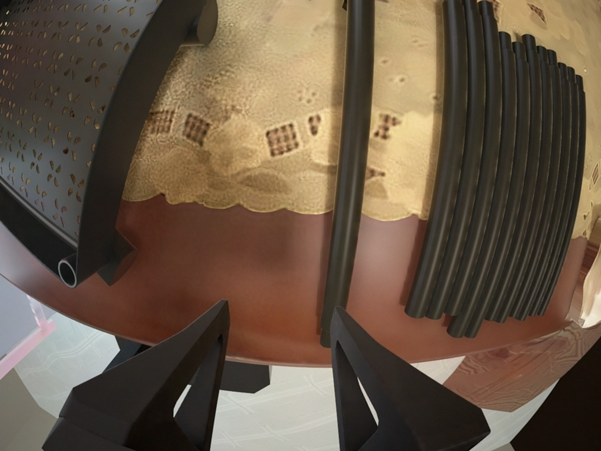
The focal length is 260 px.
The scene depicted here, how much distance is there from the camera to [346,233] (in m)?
0.146

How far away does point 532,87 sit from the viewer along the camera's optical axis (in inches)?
4.87

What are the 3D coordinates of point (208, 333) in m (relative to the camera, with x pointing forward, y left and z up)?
(0.076, 0.030, -0.035)

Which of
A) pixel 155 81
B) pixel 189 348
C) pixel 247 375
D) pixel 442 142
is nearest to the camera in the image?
pixel 189 348

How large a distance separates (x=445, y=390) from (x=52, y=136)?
0.243 m

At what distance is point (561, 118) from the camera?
12.6 cm

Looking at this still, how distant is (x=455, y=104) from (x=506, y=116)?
0.048 metres

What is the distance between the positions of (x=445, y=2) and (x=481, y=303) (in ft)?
0.748

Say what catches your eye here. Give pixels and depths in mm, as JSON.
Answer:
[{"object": "black leg", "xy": [344, 217], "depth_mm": 144}, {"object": "black tray", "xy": [113, 249], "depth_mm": 141}]

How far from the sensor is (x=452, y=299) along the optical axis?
16.5cm

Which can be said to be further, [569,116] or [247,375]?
[247,375]

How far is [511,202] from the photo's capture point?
146mm

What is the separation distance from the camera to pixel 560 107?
12.3 centimetres

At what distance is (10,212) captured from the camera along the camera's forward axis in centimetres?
11.0

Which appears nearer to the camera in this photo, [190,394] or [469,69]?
[190,394]

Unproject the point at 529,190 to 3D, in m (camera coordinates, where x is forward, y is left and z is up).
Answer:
(0.142, -0.174, 0.027)

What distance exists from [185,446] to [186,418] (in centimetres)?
2.4

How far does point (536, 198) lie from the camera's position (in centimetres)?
14.5
